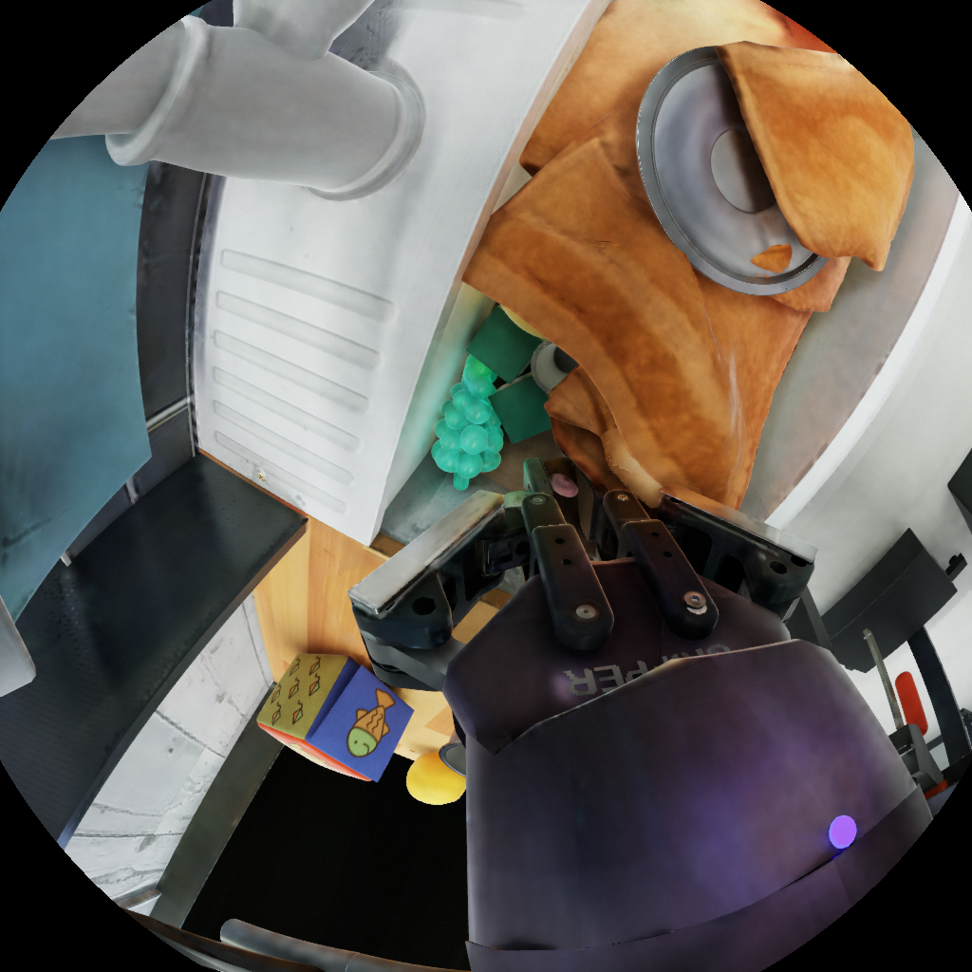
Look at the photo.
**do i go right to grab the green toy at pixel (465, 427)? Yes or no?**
No.

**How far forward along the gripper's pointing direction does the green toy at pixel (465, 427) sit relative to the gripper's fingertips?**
Something like 4.4 cm.

